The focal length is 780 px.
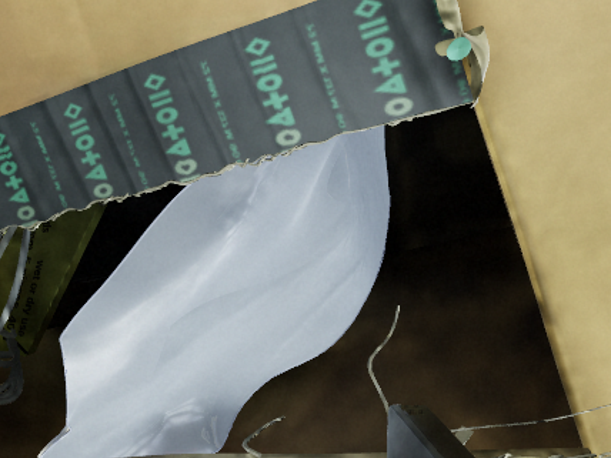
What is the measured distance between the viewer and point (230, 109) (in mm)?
220

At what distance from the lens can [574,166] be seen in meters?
0.23

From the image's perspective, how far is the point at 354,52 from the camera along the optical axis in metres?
0.20

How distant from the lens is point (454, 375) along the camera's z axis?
368 mm

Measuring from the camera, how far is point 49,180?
243 millimetres

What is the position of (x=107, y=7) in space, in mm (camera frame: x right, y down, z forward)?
(-57, -64, 217)

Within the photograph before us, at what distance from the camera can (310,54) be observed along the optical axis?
0.21m

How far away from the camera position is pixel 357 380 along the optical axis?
38.7cm

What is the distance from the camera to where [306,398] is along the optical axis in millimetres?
387

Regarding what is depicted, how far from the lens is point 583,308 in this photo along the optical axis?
24.0cm

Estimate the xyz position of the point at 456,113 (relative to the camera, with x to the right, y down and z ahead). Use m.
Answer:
(0.079, -0.064, 0.445)

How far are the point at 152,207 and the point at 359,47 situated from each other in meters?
0.18

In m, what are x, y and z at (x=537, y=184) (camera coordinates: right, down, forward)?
(0.060, -0.013, 0.226)
